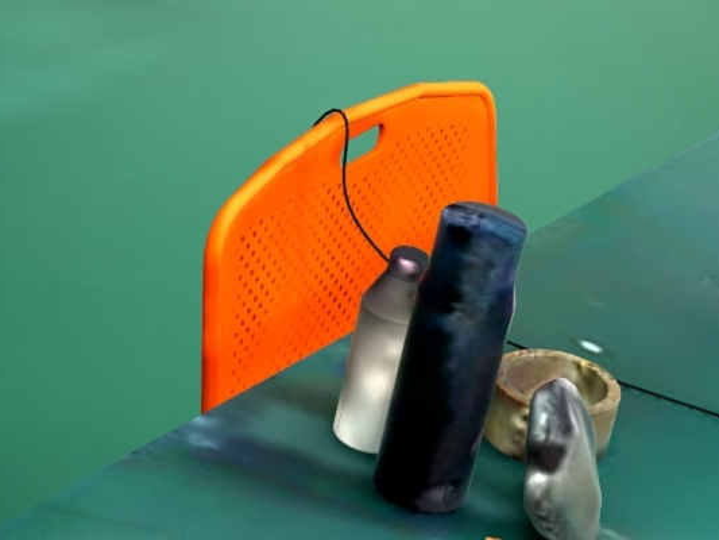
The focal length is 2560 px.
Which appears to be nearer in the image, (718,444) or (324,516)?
(324,516)

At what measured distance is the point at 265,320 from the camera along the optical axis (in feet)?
6.578

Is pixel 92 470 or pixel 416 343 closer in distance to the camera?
pixel 416 343

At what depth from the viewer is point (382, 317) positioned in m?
1.731

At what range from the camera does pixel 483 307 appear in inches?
65.14

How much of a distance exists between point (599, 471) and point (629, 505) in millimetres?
44

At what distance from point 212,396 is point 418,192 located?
12.35 inches

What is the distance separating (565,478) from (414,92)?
0.523 m

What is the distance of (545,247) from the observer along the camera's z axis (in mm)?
2147

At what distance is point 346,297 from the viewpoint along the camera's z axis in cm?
210.7

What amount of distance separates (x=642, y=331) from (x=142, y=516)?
21.54 inches

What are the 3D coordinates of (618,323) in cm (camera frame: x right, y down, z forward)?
(20.6, 4.2, 204.4)

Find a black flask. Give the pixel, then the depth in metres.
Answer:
(472, 267), 1.644 metres

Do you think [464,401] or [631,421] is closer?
[464,401]

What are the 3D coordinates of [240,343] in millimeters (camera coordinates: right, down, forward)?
(-92, 57, 1982)

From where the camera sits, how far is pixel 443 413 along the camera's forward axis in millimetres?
1684

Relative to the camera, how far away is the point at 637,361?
6.530ft

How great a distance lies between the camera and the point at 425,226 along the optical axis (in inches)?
86.46
